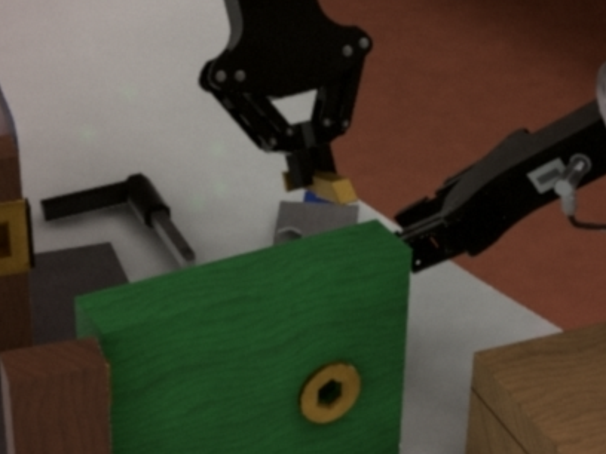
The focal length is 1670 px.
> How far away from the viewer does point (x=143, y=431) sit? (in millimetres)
693 mm
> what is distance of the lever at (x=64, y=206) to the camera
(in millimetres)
984 mm
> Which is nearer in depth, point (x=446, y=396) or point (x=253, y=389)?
Point (x=253, y=389)
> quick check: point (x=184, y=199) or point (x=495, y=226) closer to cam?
Point (x=495, y=226)
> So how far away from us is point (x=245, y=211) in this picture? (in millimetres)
1003 mm
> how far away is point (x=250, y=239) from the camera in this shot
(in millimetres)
975 mm
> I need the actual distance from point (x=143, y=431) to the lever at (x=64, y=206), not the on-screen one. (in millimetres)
316 mm
